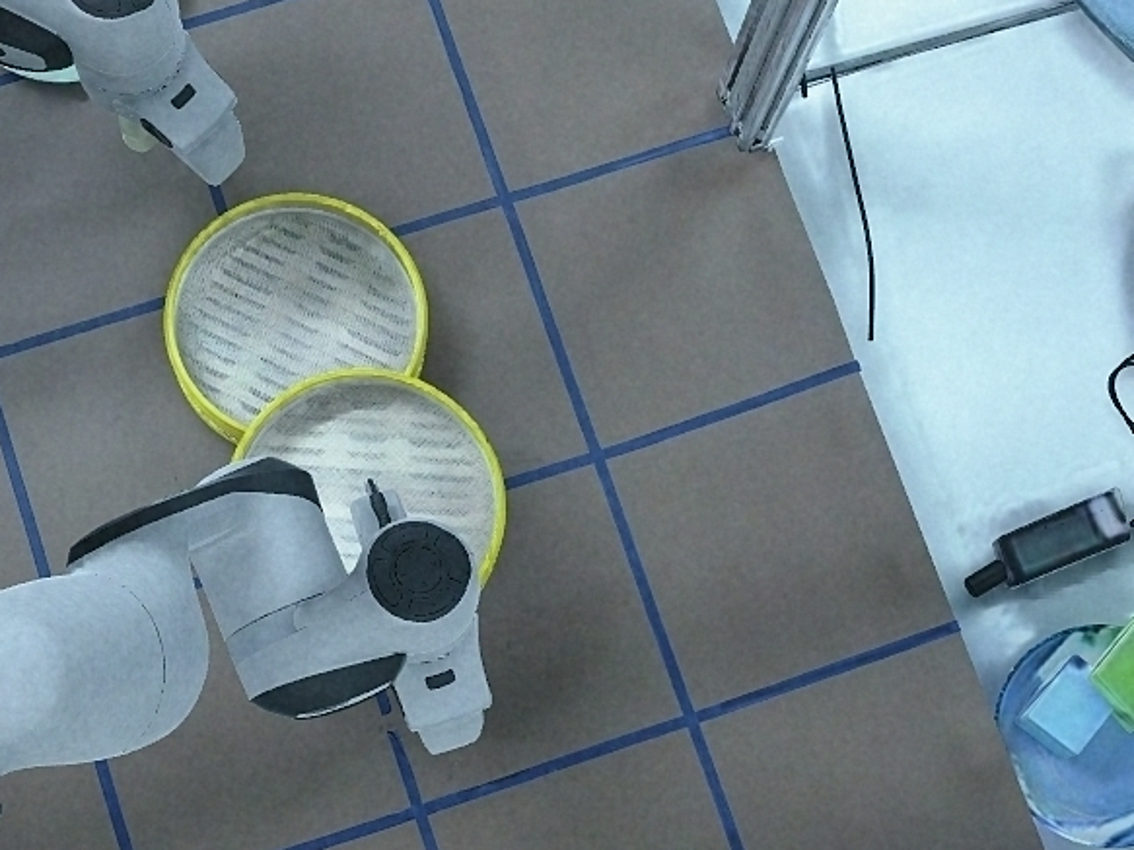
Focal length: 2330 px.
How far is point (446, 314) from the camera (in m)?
2.02
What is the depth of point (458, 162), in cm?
205.6
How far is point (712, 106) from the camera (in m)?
2.07
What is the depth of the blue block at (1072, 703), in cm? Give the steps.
Physical size ≈ 6.4 cm
Endpoints: (1042, 742), (1089, 682)
Size in the image = √((1089 - 1042)² + (742 - 682)²) = 76 px
Depth = focal length × physical size / size in the image = 2330 × 6.4 / 76 = 196.2 cm
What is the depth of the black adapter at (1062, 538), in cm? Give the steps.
Physical size ≈ 15.1 cm
Endpoints: (965, 578), (1124, 513)
Size in the image = √((1124 - 965)² + (578 - 513)²) = 172 px
Depth = focal length × physical size / size in the image = 2330 × 15.1 / 172 = 204.6 cm
